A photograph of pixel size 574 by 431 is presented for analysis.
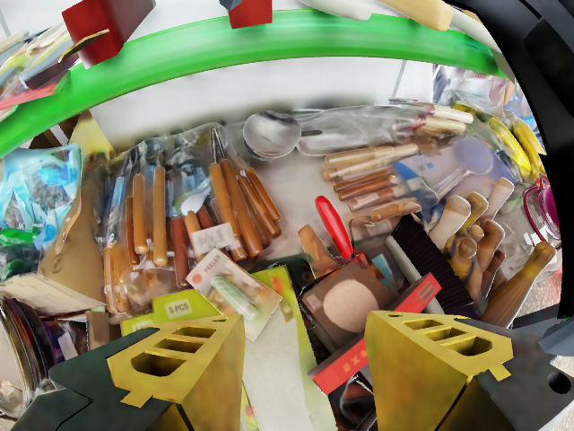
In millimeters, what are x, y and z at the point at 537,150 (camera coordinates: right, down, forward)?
(640, -166, 389)

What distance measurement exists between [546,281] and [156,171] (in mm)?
1250

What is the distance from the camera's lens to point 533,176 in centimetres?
44.8

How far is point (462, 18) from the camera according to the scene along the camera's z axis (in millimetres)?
160

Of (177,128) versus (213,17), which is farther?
(177,128)

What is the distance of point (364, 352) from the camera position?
0.817ft

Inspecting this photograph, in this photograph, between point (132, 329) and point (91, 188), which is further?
point (91, 188)

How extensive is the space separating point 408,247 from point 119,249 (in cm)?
51.7

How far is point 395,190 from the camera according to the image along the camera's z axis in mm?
463

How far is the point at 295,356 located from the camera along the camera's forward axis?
292 mm

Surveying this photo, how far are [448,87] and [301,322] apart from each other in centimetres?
79.5

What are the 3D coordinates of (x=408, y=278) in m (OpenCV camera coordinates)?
(0.206, 0.107, 0.379)

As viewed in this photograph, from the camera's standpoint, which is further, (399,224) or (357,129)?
(357,129)

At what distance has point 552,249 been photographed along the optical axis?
24.0 cm

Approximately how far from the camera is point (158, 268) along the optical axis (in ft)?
1.215

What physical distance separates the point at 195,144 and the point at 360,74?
42.8 centimetres

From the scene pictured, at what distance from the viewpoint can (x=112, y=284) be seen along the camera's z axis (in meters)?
0.366
